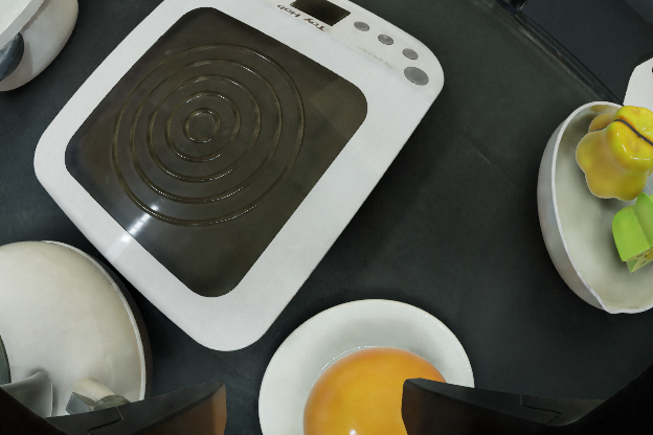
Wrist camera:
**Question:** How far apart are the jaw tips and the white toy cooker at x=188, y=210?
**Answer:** about 9.8 cm

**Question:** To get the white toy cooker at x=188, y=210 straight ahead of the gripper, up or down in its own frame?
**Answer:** up

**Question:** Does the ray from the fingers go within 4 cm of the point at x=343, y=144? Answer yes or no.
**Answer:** no

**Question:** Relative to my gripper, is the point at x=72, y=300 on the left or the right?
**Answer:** left

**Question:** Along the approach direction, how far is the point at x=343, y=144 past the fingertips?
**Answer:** about 6.6 cm

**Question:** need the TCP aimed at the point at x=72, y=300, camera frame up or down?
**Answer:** up

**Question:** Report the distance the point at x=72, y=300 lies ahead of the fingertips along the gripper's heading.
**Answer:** about 5.3 cm

